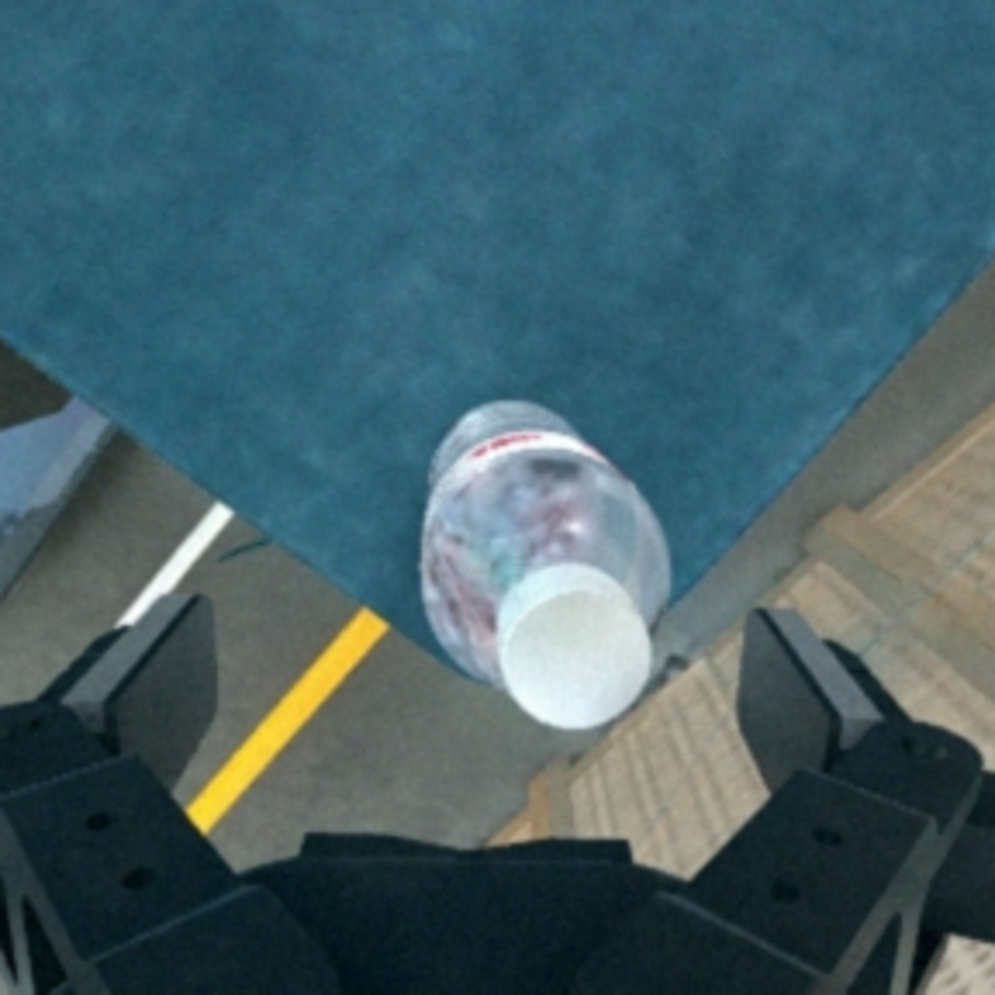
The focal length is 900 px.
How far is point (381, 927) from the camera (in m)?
0.074
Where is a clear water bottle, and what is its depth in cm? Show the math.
Position in the image: (519, 502)
Endpoints: (421, 578), (638, 493)
Size in pixels = sqrt((638 - 421)^2 + (578 - 493)^2) = 233 px
True size ≈ 6.2 cm
Depth = focal length * true size / size in pixels = 900 * 6.2 / 233 = 23.9 cm
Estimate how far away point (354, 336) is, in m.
0.379
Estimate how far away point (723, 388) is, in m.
0.385
